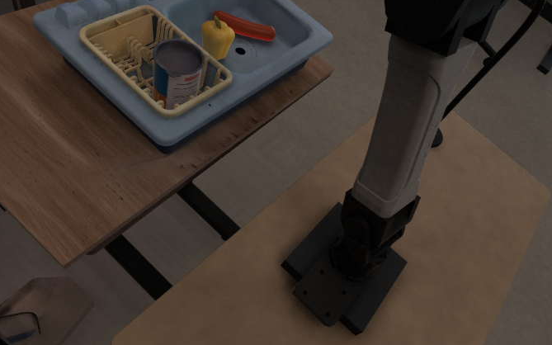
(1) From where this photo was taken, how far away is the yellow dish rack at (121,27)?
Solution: 57.8 centimeters
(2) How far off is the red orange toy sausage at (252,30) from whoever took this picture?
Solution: 71.9 centimeters
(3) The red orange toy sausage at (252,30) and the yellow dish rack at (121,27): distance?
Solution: 23.1 centimeters
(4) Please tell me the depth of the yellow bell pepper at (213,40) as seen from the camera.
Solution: 63.4 centimeters
